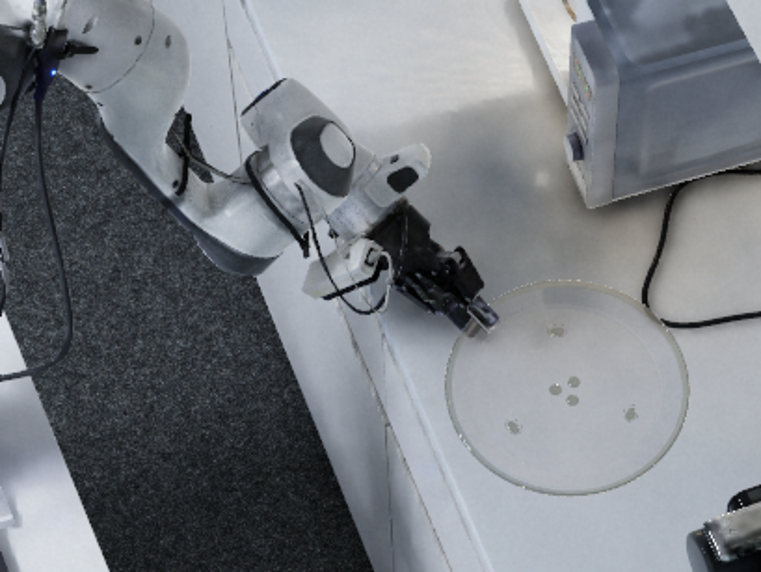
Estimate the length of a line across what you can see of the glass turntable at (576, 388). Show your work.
Physical size ≈ 26.9 cm
Endpoints: (445, 388), (690, 388)
Size in the image = 690 - 445 = 245 px
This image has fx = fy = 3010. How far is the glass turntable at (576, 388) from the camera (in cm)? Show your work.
Depth = focal length * physical size / size in the image = 3010 * 26.9 / 245 = 330.5 cm
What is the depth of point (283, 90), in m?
3.164
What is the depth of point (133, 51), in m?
2.923
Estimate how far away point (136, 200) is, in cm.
450.0
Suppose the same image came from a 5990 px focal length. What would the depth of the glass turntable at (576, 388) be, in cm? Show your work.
Depth = focal length * physical size / size in the image = 5990 * 26.9 / 245 = 657.7 cm
